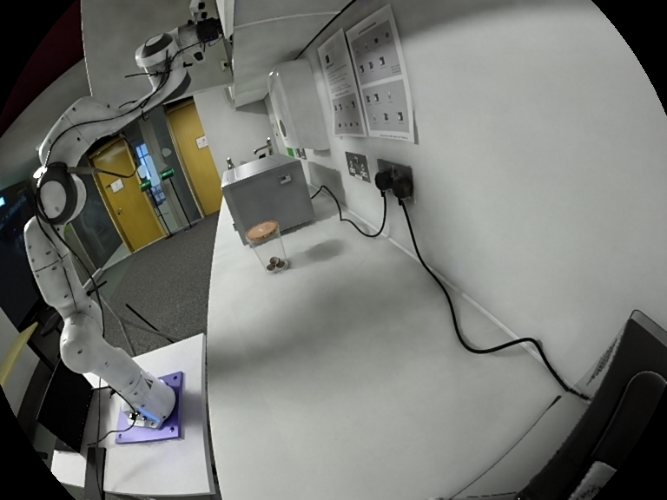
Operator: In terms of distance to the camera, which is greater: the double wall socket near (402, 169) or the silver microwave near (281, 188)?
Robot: silver microwave
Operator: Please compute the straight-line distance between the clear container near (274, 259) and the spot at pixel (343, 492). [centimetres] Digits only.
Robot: 58.1
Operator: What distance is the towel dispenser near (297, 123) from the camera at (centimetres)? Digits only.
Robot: 80.5
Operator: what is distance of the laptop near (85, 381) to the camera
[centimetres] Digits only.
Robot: 54.0
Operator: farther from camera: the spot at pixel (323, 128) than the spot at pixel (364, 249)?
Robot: Yes
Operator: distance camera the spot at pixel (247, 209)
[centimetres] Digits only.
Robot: 82.3
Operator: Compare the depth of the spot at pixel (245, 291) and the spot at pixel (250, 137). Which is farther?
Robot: spot at pixel (250, 137)
